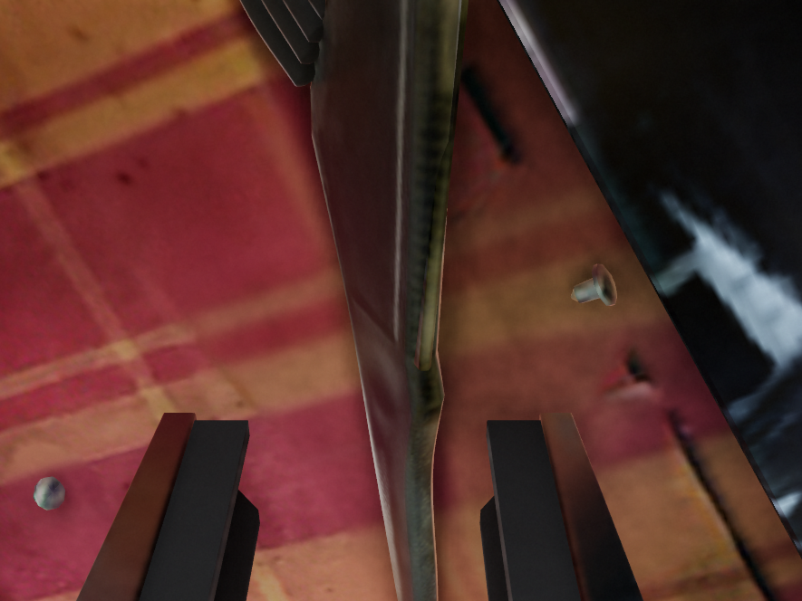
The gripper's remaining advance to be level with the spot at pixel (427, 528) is 5 millimeters.
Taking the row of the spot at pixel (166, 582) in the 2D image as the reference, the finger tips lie above it.
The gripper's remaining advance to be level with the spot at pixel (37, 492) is 21 millimeters.
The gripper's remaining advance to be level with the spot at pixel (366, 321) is 8 millimeters.
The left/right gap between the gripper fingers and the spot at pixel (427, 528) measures 9 millimeters to the right.
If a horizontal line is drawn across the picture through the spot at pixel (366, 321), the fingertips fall below it.
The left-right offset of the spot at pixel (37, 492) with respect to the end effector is 61 millimeters to the left.
